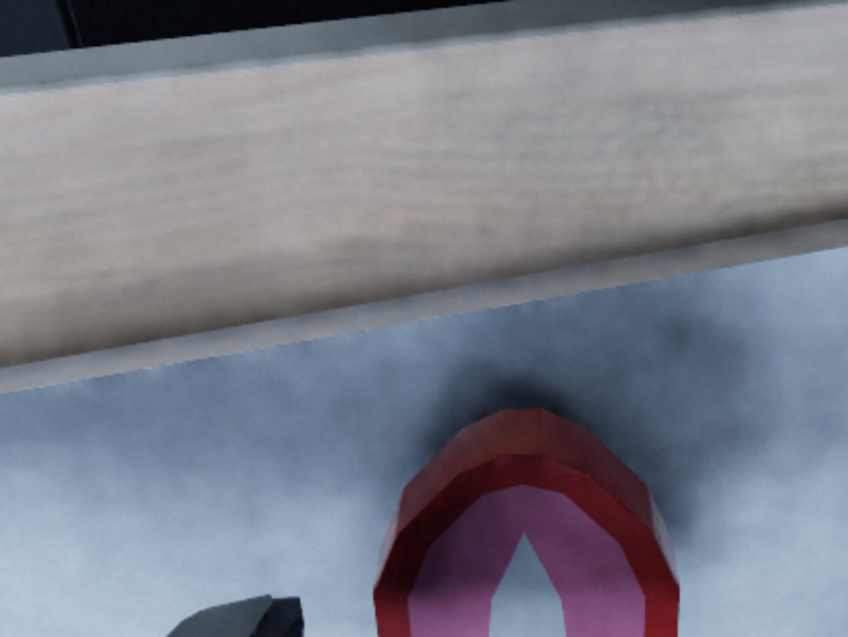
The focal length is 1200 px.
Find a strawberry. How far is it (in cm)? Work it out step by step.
Location: (479, 546)
Edge pixels: (379, 557), (675, 557)
Apparent span = 675 - 379 = 296 px
Real span: about 3.8 cm
Depth = focal length * real span / apparent span = 1200 * 3.8 / 296 = 15.4 cm
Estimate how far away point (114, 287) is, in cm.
16.5
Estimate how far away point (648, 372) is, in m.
0.161
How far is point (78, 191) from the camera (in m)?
0.157
